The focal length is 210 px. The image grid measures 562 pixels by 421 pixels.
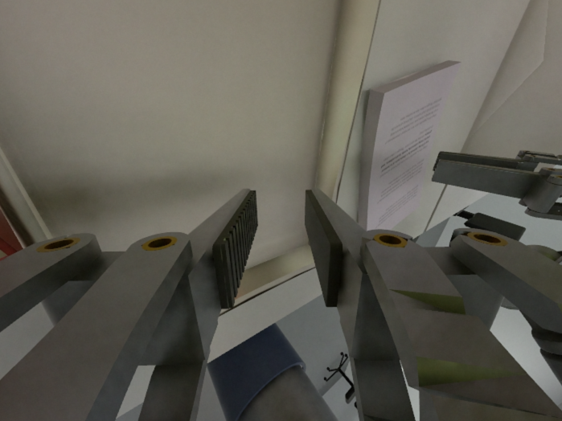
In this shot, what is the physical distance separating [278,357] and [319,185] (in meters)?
0.349

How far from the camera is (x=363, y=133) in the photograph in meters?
0.308

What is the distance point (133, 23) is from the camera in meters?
0.136

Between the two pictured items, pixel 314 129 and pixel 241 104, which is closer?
pixel 241 104

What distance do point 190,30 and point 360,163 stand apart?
0.902 ft

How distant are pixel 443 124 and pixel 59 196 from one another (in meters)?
0.645

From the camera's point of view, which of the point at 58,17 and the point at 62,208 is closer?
the point at 58,17

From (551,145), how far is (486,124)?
0.141 meters

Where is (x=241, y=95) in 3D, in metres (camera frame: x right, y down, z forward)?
(-0.035, -0.103, 0.189)

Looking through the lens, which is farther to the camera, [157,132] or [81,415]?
[157,132]

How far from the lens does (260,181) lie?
9.33 inches

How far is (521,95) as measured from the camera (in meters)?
0.504

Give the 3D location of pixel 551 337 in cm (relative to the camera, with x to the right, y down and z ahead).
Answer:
(46.3, 21.7, 33.1)

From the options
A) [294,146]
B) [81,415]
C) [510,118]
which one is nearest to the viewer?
[81,415]

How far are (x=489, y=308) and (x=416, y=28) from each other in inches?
15.72

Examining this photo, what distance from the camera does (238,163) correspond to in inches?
8.38

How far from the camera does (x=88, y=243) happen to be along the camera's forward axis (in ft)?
0.136

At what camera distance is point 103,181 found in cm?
15.7

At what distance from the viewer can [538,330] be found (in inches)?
13.88

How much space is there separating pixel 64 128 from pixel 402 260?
0.197 m

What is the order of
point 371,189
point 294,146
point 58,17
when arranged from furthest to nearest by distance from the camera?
1. point 371,189
2. point 294,146
3. point 58,17

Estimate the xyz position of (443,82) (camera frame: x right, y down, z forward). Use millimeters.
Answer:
(268, -210, 337)

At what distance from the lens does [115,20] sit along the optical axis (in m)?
0.131
